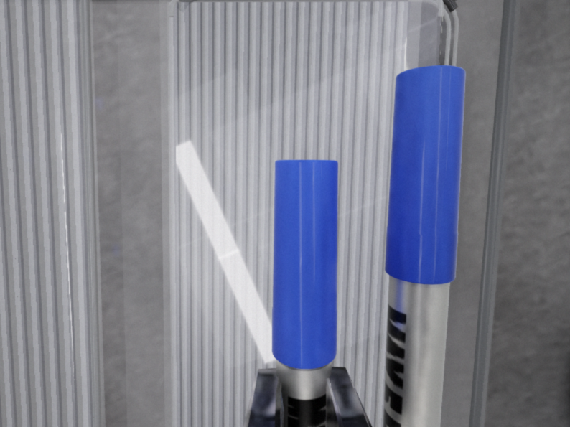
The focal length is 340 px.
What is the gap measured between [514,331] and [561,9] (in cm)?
9.1

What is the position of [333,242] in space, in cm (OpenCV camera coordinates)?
(1.1, 0.7, 7.8)

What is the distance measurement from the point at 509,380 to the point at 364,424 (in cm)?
6.5

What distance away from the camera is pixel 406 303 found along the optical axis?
0.080m

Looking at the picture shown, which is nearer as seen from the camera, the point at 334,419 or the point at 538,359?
the point at 334,419

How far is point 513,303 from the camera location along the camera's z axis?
0.100 m

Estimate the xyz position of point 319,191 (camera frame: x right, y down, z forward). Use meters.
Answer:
(0.008, -0.005, 0.074)

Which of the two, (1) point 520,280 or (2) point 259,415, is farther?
(1) point 520,280

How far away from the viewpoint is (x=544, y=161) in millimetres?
95

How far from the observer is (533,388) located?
10.3 centimetres

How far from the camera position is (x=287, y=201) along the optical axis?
0.076m

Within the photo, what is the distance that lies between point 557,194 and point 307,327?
0.081 meters

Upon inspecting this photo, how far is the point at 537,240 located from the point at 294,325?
7.5cm

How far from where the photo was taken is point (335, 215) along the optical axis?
7.8cm

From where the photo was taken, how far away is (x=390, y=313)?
8.5cm

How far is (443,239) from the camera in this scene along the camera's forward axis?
0.075 meters
